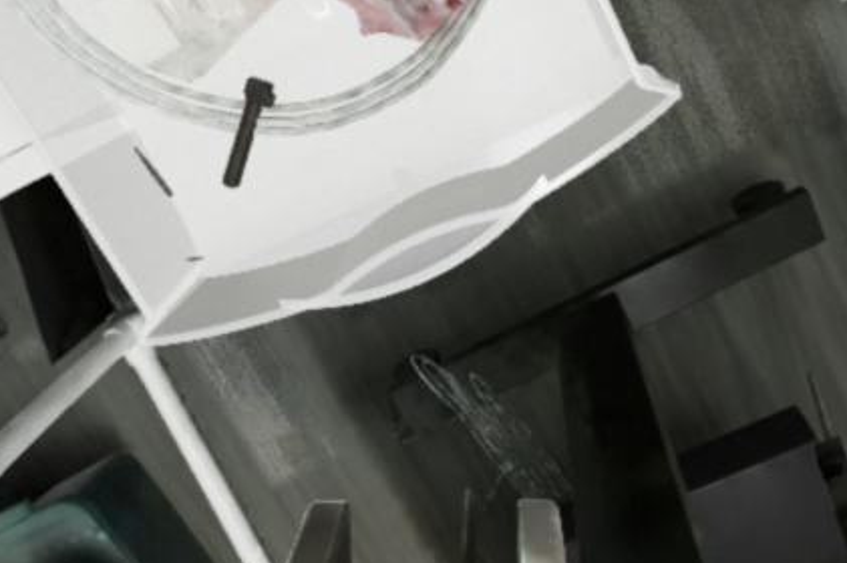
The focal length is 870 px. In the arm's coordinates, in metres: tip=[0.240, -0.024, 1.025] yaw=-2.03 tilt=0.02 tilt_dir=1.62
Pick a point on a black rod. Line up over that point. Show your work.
Black rod: at (258, 99)
Where the gripper would land: (504, 49)
Error right in the image ≈ -0.062 m
Error up in the image ≈ 0.064 m, after correcting for the viewing angle (in raw pixels, the point is below the landing spot)
Image right, in the arm's axes = (cos(yaw), sin(yaw)) = (cos(-2.03), sin(-2.03)) = (-0.443, -0.896)
Image up, in the arm's axes = (-sin(yaw), cos(yaw)) = (0.896, -0.443)
Move = error right · image right + error up · image up = -0.062 · (-0.443, -0.896) + 0.064 · (0.896, -0.443) = (0.085, 0.027) m
Goal = tip + move = (0.240, -0.024) + (0.085, 0.027) = (0.325, 0.003) m
Length of the move = √(0.085² + 0.027²) = 0.089 m
Lined up to begin with (within 0.02 m)? 0.089 ≥ 0.02, so no
